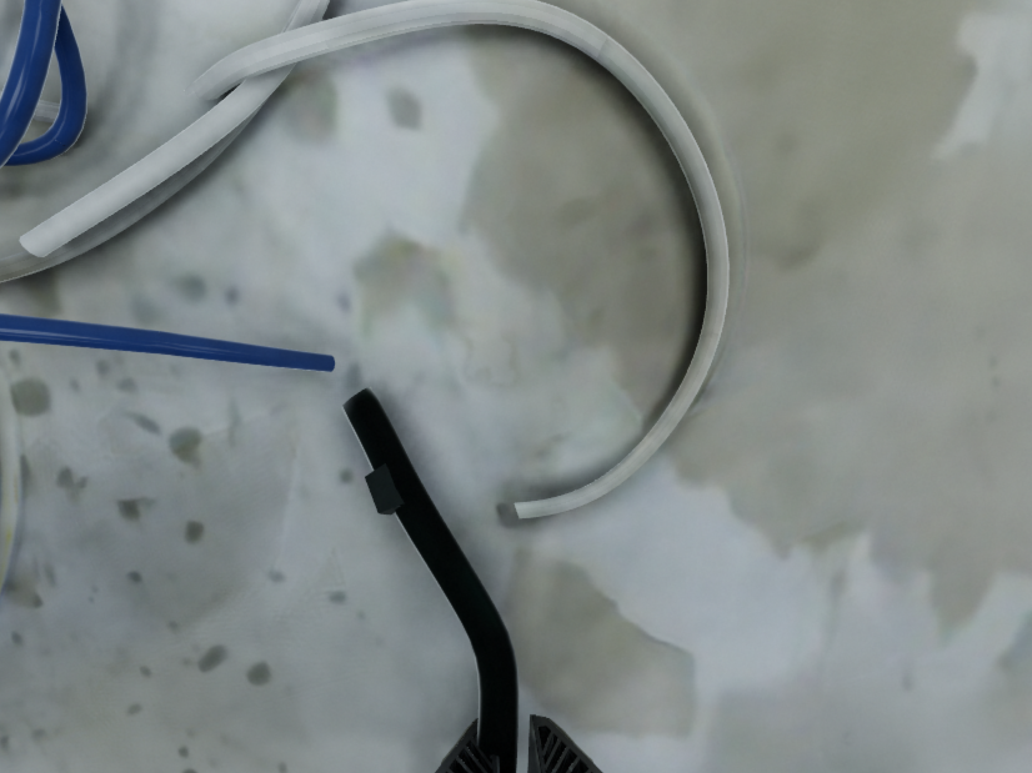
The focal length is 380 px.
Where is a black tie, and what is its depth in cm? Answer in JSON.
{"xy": [394, 477], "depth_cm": 9.9}
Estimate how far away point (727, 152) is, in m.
0.108
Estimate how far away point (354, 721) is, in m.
0.129
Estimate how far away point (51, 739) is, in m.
0.131
